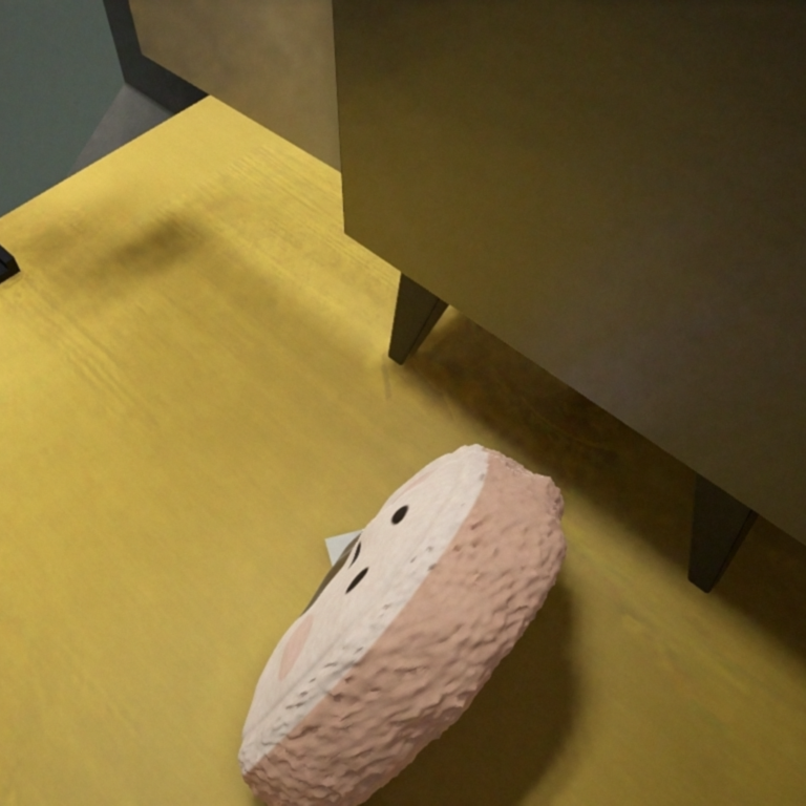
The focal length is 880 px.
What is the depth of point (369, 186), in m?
0.509
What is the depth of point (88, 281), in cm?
71.7
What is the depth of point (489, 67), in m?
0.386
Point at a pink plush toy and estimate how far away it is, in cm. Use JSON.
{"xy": [376, 676], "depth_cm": 38.8}
